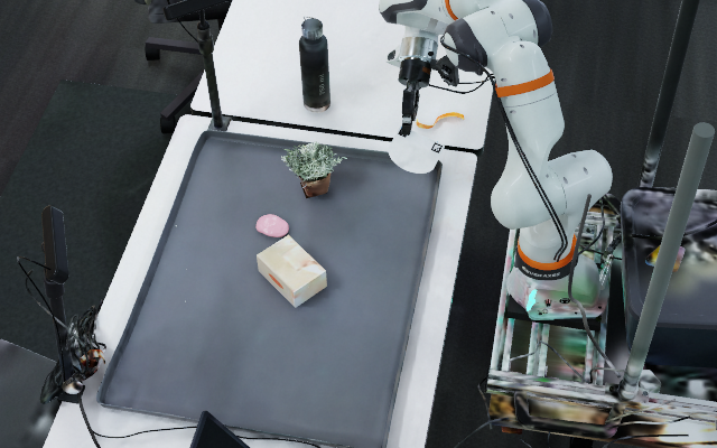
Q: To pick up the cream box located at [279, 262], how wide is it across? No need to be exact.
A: approx. 0.1 m
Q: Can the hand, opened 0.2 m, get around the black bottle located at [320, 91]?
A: yes
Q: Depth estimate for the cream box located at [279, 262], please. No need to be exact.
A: approx. 2.5 m
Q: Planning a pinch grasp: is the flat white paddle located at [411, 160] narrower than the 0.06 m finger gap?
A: no
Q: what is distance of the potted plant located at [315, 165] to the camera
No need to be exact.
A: approx. 2.6 m
